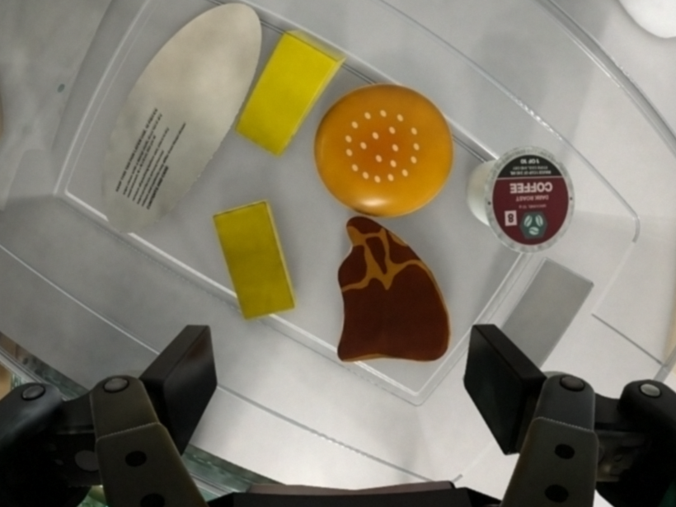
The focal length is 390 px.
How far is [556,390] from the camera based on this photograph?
0.065m

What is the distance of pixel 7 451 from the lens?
44 mm

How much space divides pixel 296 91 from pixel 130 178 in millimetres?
105

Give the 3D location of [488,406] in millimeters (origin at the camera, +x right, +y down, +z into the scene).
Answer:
(40, 40, 93)

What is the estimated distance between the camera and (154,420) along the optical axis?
0.057 metres

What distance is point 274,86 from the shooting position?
0.594 ft

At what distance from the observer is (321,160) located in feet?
0.635

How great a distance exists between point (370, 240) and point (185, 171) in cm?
10.7

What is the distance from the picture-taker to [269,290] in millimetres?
205

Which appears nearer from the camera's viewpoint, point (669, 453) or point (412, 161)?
point (669, 453)

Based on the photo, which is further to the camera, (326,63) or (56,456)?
(326,63)

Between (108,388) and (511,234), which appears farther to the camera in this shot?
(511,234)

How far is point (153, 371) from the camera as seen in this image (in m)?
0.079

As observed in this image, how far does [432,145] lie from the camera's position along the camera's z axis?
0.188m

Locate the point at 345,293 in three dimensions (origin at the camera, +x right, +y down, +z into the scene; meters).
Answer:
(0.004, 0.021, 0.208)

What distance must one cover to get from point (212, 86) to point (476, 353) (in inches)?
7.13

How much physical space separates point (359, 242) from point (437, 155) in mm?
60

